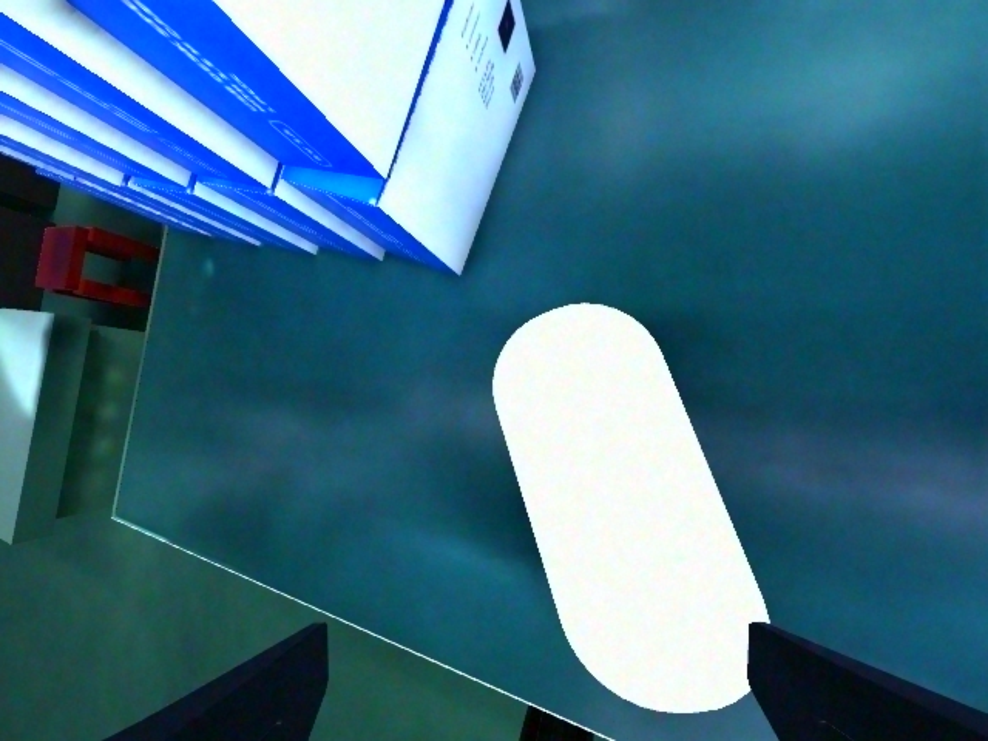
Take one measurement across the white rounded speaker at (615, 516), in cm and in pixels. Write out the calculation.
Actual size ≈ 7.9 cm
Edges: (538, 549), (713, 477)
Apparent size = √((713 − 538)² + (549 − 477)²) = 189 px
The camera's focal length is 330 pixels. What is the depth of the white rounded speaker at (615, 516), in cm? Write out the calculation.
Distance = focal length × actual size ÷ apparent size = 330 × 7.9 ÷ 189 = 13.8 cm
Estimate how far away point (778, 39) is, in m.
0.218
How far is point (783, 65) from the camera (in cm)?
21.6
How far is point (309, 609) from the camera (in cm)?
121.8
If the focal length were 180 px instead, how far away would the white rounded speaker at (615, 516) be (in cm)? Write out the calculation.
Distance = focal length × actual size ÷ apparent size = 180 × 7.9 ÷ 189 = 7.5 cm
